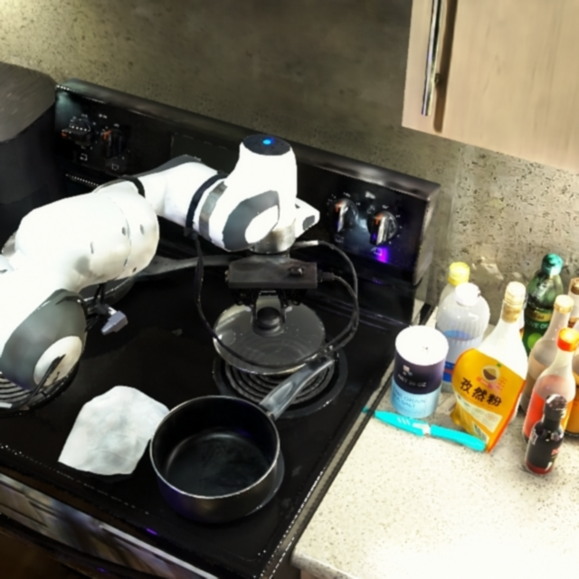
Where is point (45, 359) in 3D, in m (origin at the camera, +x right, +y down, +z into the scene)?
(-0.267, 0.077, 1.066)

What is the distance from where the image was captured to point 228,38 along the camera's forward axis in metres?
1.721

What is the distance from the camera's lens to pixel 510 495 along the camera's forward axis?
1.556m

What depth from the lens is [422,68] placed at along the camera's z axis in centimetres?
121.9

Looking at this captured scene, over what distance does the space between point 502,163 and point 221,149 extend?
19.30 inches

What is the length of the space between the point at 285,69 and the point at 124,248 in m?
0.668

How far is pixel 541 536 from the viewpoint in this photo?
1.500 m

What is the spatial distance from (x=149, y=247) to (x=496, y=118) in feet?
1.507

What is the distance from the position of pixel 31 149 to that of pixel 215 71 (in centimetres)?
38.6

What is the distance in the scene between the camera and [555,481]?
1.576 meters

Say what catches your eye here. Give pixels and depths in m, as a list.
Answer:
- black saucepan (235,458): 1.537 m
- teal knife (405,422): 1.656 m
- white napkin (118,433): 1.588 m
- yellow spice bag (490,396): 1.583 m

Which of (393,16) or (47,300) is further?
(393,16)

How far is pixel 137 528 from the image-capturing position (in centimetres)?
146.3

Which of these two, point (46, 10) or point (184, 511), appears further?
point (46, 10)

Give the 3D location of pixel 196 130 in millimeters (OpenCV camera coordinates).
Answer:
(-165, -283, 1734)

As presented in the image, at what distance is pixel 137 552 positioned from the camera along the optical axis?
60.09 inches

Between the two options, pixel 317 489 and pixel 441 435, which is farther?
pixel 441 435

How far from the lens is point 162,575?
1.536 metres
